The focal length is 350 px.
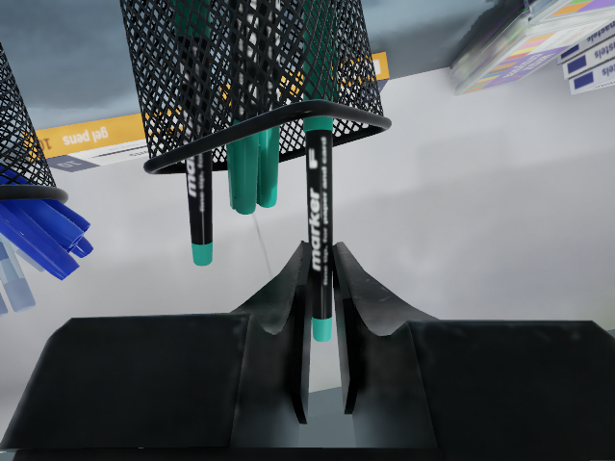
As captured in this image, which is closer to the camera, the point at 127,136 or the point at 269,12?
the point at 269,12

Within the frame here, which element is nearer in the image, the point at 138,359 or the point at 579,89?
the point at 138,359

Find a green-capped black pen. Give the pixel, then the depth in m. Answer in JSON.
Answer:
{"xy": [197, 225], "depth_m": 0.147}

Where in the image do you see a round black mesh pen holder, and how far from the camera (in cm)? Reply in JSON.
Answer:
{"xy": [22, 192], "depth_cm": 11.8}

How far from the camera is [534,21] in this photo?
9.38 inches

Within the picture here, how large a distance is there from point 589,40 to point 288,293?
0.40m

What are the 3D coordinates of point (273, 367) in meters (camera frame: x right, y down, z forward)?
(-0.005, 0.021, 0.054)

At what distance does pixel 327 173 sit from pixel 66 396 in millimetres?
122

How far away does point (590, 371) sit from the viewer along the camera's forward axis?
3.1cm

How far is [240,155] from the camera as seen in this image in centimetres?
15.8

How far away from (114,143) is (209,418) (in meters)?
0.38

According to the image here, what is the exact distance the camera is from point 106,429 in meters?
0.03

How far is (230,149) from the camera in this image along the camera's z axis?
0.16m

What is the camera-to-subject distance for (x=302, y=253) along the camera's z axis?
13.0 centimetres

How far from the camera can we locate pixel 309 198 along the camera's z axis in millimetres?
146

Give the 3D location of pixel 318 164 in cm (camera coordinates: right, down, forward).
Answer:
(0.4, -2.7, 14.2)

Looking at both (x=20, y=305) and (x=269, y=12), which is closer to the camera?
(x=269, y=12)

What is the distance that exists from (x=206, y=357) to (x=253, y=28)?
0.09 m

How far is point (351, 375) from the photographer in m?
0.08
